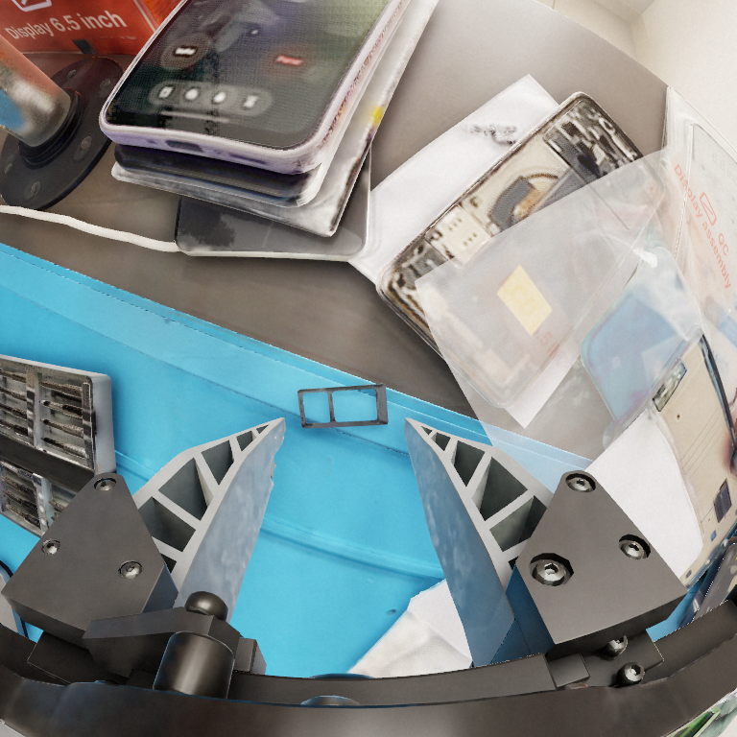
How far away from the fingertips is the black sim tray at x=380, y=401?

0.018 m.

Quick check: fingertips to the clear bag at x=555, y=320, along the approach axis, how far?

0.013 m.

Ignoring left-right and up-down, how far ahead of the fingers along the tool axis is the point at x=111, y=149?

0.049 m.

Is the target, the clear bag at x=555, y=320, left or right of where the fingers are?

Right.

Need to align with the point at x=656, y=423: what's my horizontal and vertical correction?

0.137 m to the right, 0.011 m down.

